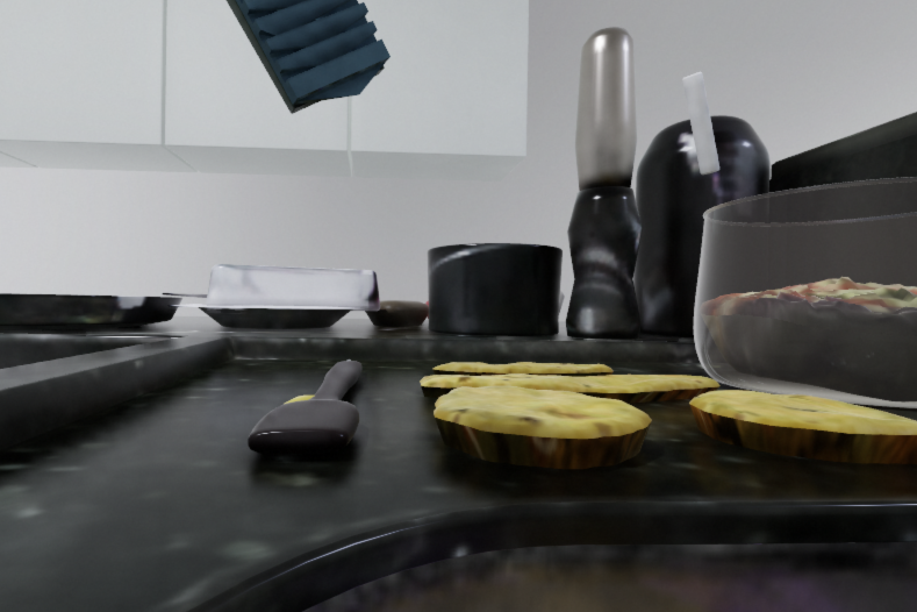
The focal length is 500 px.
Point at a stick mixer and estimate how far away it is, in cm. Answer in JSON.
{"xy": [611, 233], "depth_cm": 48.1}
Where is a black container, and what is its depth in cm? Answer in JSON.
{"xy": [496, 274], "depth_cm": 50.2}
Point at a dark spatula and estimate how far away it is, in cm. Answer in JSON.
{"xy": [299, 417], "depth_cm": 17.4}
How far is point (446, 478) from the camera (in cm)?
14.4
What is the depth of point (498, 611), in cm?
12.4
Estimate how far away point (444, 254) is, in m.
0.530
